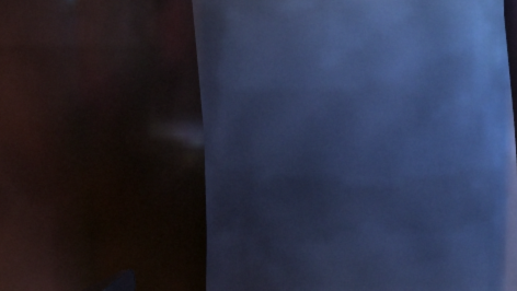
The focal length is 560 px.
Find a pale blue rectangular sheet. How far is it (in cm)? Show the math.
Pixel: (383, 107)
Opposite edges: (202, 113), (511, 95)
Span in pixels = sqrt((511 - 202)**2 + (113 - 95)**2) = 310 px
Real span ~ 6.9 cm
Distance = focal length * real span / span in pixels = 560 * 6.9 / 310 = 12.5 cm
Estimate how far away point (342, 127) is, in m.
0.126
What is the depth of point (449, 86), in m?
0.127
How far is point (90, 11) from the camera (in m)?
0.133
